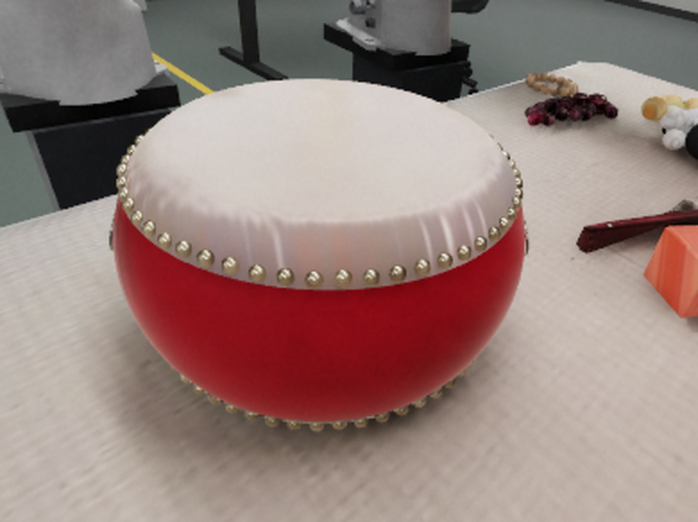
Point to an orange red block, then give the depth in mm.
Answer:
(697, 265), 334 mm

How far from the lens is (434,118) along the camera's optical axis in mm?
302

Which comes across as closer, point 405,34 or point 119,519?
point 119,519

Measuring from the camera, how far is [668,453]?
269mm

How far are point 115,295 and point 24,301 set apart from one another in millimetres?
55

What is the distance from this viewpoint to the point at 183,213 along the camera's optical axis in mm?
222

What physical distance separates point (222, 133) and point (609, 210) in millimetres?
383

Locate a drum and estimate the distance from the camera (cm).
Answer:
(355, 297), 20.9 cm

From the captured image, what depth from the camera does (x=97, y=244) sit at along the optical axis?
41.2 cm

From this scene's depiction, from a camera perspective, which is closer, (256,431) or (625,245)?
(256,431)

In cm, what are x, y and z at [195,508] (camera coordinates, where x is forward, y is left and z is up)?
(25.1, 6.9, -11.5)

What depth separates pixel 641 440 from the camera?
0.275 meters

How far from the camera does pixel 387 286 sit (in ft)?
0.691

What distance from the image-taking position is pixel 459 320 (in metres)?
0.230

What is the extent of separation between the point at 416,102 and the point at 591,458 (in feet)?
0.777

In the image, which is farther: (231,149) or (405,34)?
(405,34)

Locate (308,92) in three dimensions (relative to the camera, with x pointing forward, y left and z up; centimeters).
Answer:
(32.8, 2.3, 11.1)

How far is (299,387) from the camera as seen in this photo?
0.228 m

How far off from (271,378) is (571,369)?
0.201 meters
